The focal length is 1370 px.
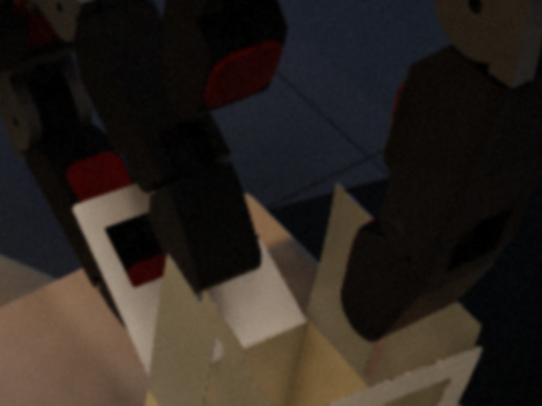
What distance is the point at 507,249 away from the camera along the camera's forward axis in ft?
4.657

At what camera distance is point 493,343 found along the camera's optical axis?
4.362 feet

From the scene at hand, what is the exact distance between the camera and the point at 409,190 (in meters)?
0.460

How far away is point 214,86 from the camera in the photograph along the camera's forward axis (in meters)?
0.552

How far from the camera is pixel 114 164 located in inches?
30.36

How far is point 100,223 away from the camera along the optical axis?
2.316 ft

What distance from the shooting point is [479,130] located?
421mm

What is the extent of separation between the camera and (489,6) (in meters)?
0.399

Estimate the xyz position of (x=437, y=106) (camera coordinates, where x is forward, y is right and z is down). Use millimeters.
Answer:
(433, 51, -30)

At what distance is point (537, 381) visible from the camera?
4.284ft
